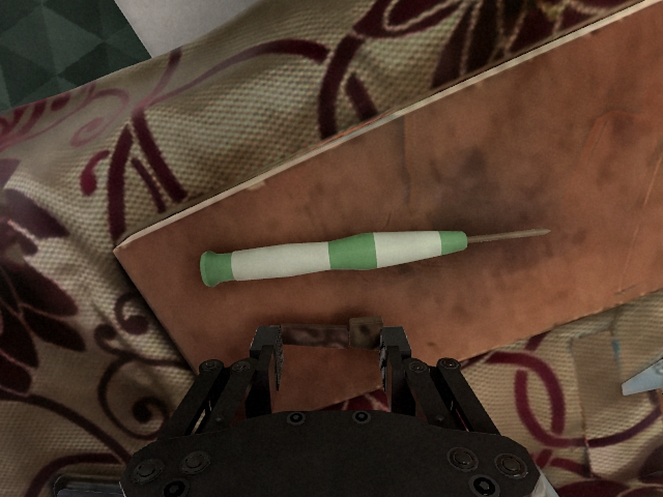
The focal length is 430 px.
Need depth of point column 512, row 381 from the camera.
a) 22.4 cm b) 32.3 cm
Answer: a)
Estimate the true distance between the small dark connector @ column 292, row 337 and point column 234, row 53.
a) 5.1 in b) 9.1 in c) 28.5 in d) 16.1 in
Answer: a)
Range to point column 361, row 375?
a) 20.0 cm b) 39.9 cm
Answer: a)
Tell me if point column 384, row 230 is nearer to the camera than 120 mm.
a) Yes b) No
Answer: b)
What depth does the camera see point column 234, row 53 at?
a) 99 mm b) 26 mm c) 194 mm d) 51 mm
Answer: c)
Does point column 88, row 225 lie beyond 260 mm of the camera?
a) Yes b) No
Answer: b)
